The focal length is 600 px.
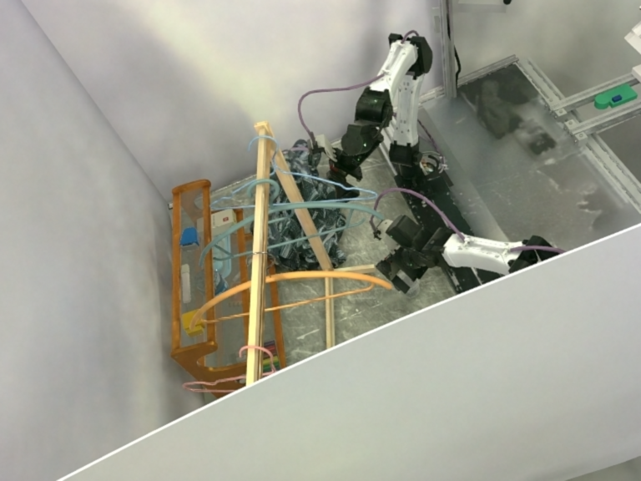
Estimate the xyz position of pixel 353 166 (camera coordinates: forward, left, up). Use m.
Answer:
(1.487, -0.082, 0.183)

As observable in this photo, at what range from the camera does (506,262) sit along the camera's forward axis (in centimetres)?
111.6

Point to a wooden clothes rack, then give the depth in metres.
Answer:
(258,291), 0.993 metres

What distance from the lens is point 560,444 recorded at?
1126mm

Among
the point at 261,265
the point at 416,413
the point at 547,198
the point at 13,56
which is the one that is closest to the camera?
the point at 416,413

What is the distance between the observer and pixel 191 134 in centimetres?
183.2

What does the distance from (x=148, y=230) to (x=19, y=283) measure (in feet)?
2.534

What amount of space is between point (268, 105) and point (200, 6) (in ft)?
1.238

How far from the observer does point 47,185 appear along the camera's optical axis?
1.140 m

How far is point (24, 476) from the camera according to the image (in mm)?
766

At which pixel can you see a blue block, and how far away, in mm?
[193,240], 1466 mm

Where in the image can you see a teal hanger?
[280, 207]

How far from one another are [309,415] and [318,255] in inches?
36.74

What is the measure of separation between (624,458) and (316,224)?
3.129 ft

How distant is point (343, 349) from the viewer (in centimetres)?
59.0

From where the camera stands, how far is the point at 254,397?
1.965 ft

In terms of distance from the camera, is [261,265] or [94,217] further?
[94,217]

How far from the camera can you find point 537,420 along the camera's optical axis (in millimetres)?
971

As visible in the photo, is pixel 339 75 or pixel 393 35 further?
pixel 339 75

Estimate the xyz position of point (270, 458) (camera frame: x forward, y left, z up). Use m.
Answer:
(0.733, 0.062, -0.266)
